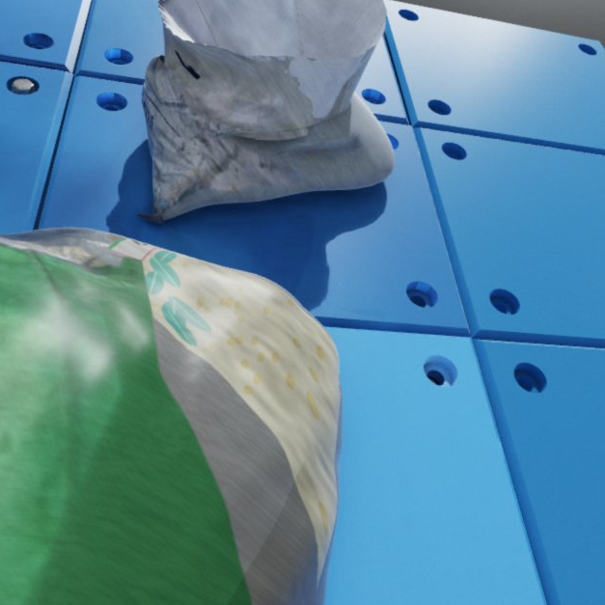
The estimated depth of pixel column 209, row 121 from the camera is 730 mm.
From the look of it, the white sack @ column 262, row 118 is 736 mm from the camera.
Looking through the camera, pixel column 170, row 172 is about 733 mm away.
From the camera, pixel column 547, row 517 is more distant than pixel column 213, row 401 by 200 mm.
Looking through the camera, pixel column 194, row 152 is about 727 mm away.
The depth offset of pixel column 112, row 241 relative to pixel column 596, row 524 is -100 mm.
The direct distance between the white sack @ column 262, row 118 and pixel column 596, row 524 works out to 558 mm.
